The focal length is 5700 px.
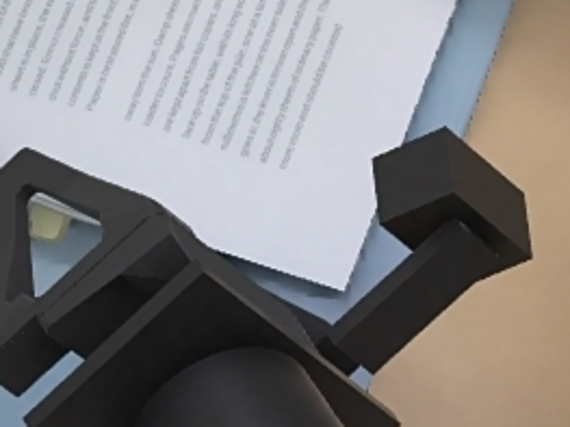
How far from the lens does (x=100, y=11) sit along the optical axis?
5.907 ft

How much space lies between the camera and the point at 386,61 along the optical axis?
1.793 metres

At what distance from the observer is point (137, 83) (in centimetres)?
178.6

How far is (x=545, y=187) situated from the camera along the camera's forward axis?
1.780 m

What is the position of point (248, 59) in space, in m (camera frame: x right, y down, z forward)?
(-0.012, -0.048, 1.790)

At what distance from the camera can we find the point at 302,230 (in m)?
1.762

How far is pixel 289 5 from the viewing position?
70.89 inches

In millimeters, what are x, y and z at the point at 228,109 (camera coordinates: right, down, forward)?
(-18, -32, 1781)

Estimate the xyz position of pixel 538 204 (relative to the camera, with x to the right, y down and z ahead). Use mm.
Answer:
(79, -3, 1777)

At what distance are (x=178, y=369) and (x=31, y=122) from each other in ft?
0.783

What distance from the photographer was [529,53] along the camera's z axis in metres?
1.804

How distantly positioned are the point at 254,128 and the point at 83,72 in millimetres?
58

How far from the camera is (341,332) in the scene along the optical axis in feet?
5.112

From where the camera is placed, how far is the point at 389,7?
70.95 inches
